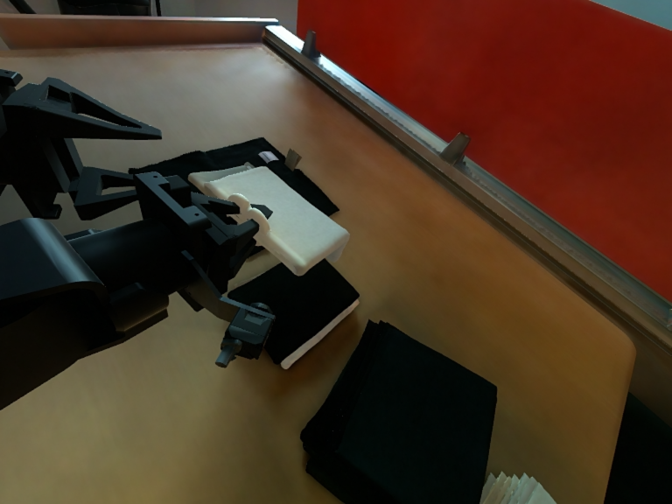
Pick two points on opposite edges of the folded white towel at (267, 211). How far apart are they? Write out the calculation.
True size ≈ 18.2 cm
Endpoints: (216, 170), (330, 261)
Apparent size = √((330 − 216)² + (261 − 170)²) = 146 px
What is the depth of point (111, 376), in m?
0.302
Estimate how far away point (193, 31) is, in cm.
84.3
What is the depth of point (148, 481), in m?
0.259
